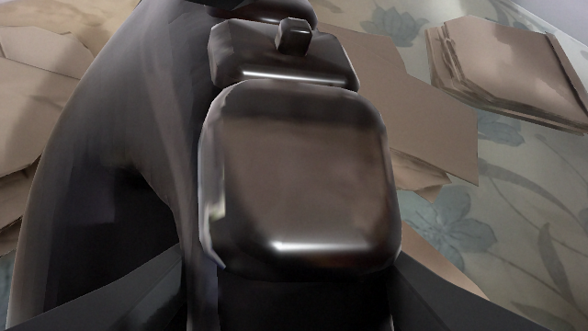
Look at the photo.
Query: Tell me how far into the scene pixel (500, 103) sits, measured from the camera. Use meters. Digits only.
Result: 0.542
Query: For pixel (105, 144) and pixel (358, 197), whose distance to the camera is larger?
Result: pixel (105, 144)
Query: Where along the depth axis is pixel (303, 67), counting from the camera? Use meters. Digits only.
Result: 0.118
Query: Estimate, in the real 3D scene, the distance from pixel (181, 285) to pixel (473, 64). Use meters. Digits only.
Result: 0.516
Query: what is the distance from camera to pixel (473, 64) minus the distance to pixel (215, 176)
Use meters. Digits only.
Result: 0.470
